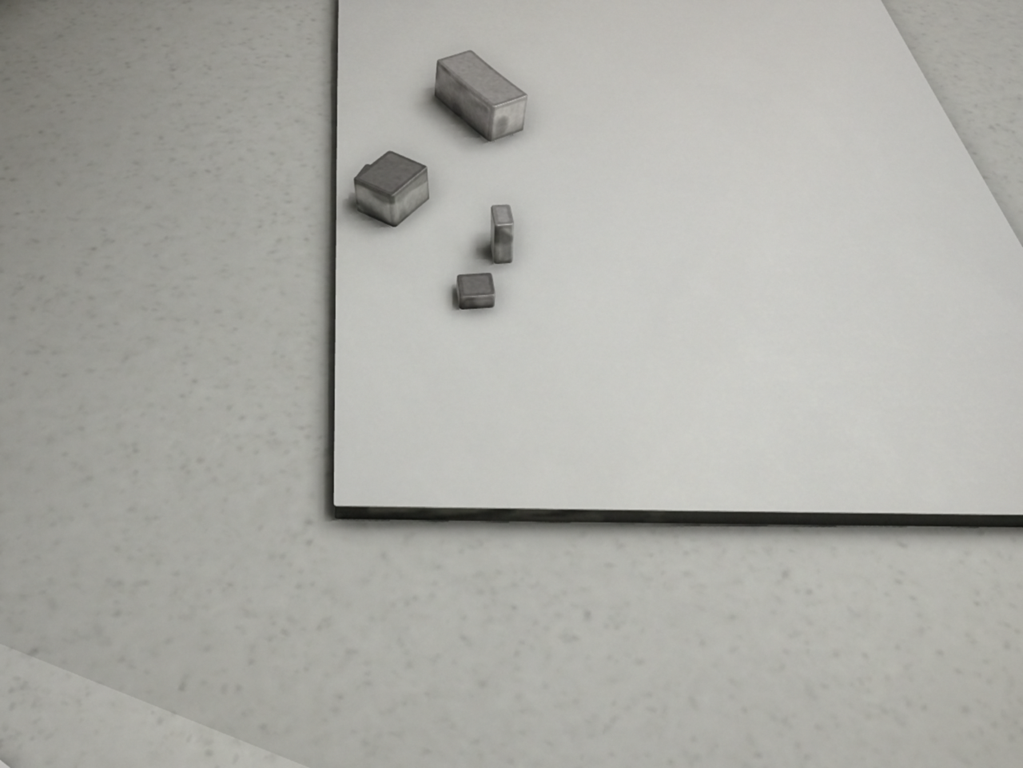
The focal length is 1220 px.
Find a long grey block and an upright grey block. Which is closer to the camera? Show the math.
Long grey block: at (488, 115), depth ≈ 55.6 cm
Upright grey block: at (506, 239), depth ≈ 49.9 cm
Depths: 49.9 < 55.6
Answer: upright grey block
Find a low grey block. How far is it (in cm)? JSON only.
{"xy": [468, 293], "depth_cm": 48.4}
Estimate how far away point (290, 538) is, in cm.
41.6
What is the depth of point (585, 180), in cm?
55.1
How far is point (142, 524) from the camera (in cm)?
41.5
